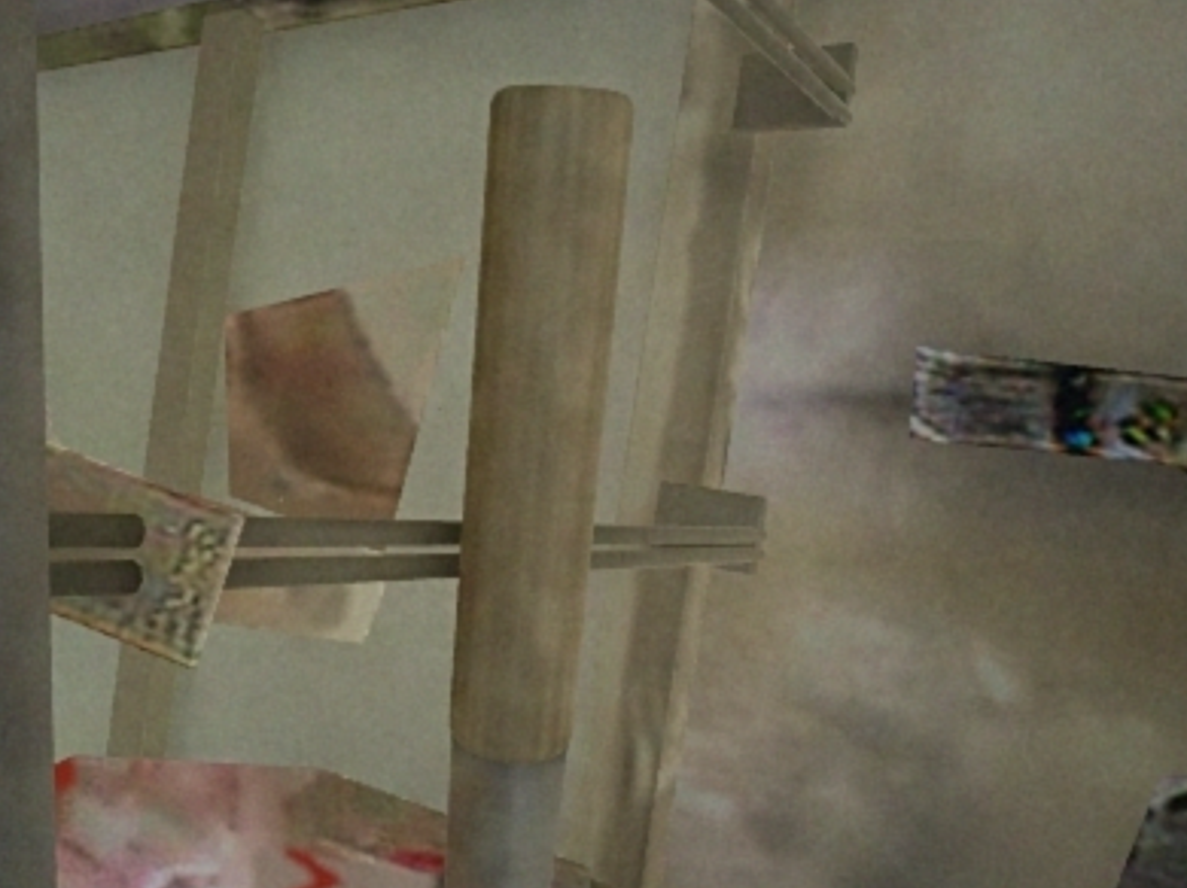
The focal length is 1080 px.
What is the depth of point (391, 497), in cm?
24.3
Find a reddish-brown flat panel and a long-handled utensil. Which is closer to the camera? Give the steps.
Reddish-brown flat panel: at (342, 442), depth ≈ 25.4 cm
Long-handled utensil: at (525, 339), depth ≈ 17.2 cm
Depths: 17.2 < 25.4
Closer to the camera: long-handled utensil
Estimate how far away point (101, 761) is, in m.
0.357
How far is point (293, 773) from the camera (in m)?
0.317
